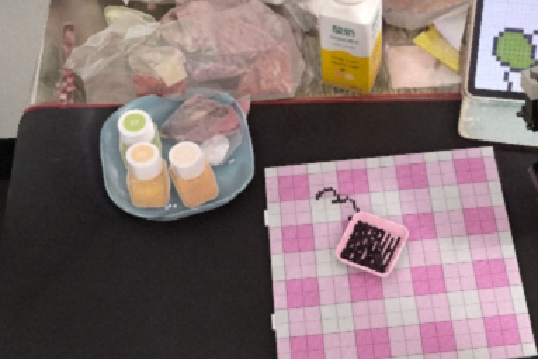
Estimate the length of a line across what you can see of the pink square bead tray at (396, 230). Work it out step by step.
True size ≈ 5.1 cm
Edge pixels: (345, 231), (398, 255)
Apparent size = √((398 − 345)² + (255 − 231)²) = 58 px
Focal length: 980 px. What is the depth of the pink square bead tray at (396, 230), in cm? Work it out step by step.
Distance = focal length × true size / apparent size = 980 × 5.1 / 58 = 86.2 cm
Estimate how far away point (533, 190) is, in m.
0.886
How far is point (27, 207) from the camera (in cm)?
87.8
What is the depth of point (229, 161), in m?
0.895
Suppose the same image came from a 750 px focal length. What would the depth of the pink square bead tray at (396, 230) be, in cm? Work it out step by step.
Distance = focal length × true size / apparent size = 750 × 5.1 / 58 = 65.9 cm
